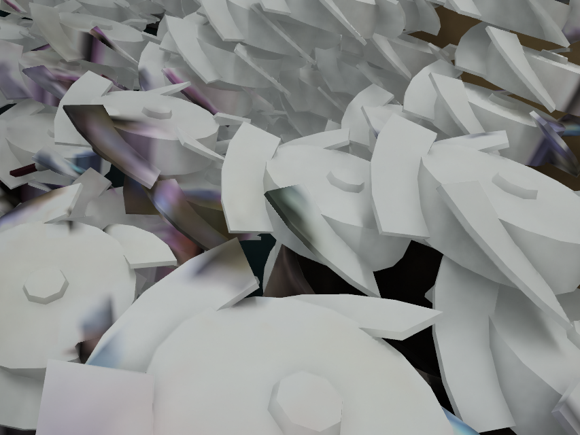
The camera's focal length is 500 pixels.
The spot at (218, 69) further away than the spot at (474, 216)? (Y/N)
Y
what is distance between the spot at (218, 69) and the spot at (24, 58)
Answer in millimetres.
71 millimetres
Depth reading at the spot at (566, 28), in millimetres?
140 millimetres
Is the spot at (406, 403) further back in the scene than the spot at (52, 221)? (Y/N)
N
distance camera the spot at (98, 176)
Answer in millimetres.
137 millimetres
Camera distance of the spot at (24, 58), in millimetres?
168 millimetres
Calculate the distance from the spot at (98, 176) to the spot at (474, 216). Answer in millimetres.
106 millimetres
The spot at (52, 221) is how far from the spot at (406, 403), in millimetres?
80 millimetres
